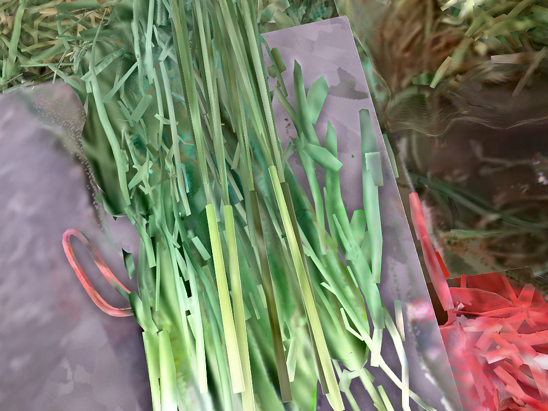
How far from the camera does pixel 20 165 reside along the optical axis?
38.7 cm

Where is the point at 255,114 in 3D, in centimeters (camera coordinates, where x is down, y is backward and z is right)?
(-6.4, -30.7, -1.3)

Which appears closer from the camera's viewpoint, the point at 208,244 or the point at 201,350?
the point at 201,350

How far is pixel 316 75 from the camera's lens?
1.248ft

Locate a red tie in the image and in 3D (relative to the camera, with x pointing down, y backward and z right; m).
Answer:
[81,278], at (0.054, -0.327, -0.143)

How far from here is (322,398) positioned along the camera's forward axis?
0.895 ft

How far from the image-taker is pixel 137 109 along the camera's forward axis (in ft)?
1.180

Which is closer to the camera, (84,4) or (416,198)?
(416,198)

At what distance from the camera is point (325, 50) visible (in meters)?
0.391

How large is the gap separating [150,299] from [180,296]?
2.6 cm

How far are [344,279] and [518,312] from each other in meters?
0.126

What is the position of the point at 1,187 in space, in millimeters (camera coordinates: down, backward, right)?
(-15, -380, -236)

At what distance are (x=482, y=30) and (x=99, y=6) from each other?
36.5 cm

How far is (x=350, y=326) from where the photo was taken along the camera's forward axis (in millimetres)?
274

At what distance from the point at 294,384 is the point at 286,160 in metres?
0.164

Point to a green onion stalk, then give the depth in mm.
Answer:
[236, 59], 331 mm

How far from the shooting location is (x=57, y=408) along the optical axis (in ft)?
0.965

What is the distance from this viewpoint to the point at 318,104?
1.171 ft
